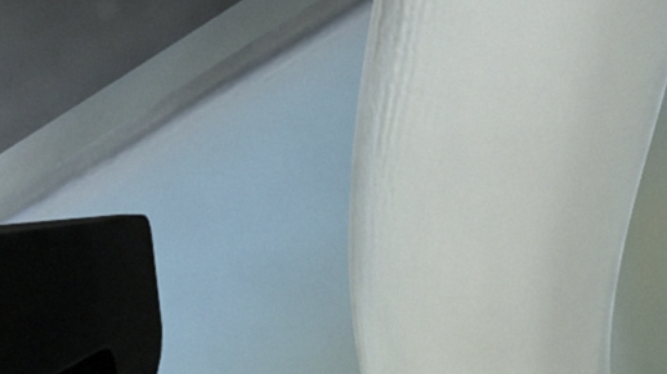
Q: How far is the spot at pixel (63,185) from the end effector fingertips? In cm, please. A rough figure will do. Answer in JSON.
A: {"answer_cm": 9}
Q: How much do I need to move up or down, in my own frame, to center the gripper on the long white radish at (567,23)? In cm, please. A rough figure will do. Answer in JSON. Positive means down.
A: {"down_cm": -2}
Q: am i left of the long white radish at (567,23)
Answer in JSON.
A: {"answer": true}
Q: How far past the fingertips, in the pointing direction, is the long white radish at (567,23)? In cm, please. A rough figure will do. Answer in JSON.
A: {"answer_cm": 3}
